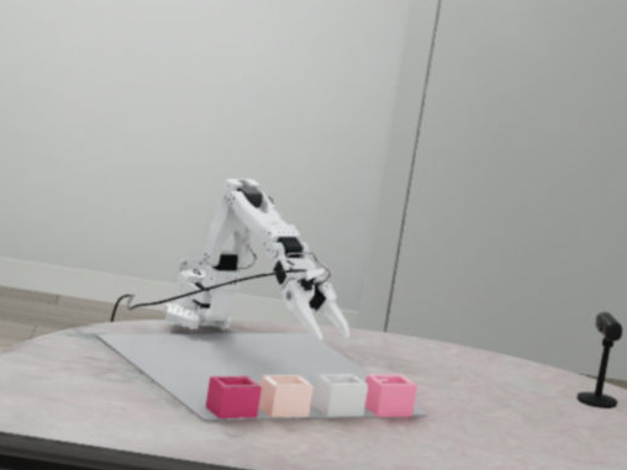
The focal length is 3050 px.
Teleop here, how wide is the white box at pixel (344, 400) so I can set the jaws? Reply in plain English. 0.08 m, roughly.
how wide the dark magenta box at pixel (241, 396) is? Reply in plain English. Roughly 0.08 m.
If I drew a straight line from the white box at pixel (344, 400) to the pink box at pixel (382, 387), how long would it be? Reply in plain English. Roughly 0.06 m.
